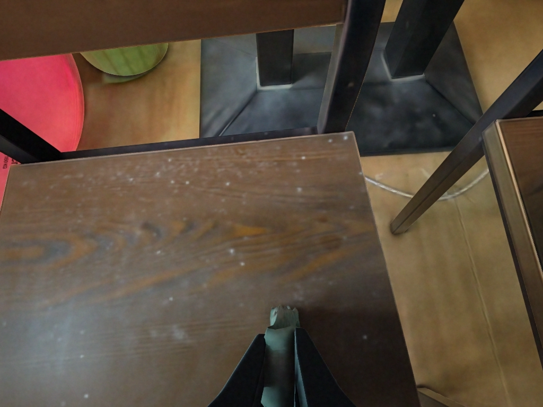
Depth estimate for the point at <42, 293>, please. Give it in mm. Number only.
311
Find the distance between the point at <251, 183> and the camera. Give it in mm. Number only.
343
How far away from the viewer does the point at <462, 136> sit (mm)? Number only.
801
Depth reading at the point at <101, 311> (mm)? Number only.
304
distance from the point at <94, 341> to the point at <251, 183> (mm)? Number only.
200
